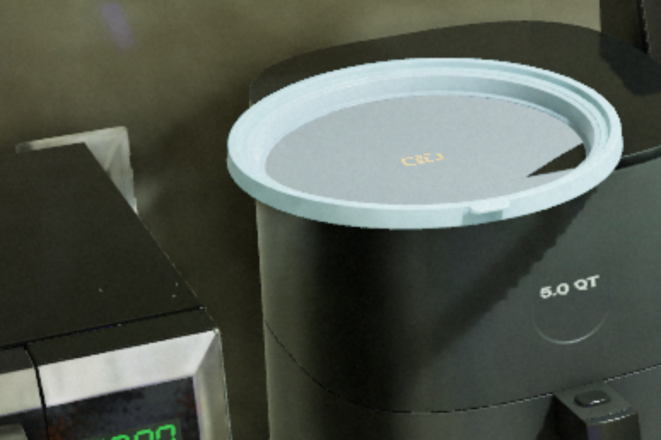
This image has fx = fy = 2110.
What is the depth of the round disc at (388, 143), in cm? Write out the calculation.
Physical span ≈ 22.2 cm
Opposite edges: (227, 143), (621, 143)
Span in pixels = 621 − 227 = 394 px
Distance = focal length × physical span ÷ span in pixels = 2110 × 22.2 ÷ 394 = 118.9 cm
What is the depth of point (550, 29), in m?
1.40
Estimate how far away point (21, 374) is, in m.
0.99
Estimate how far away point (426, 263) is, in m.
1.17
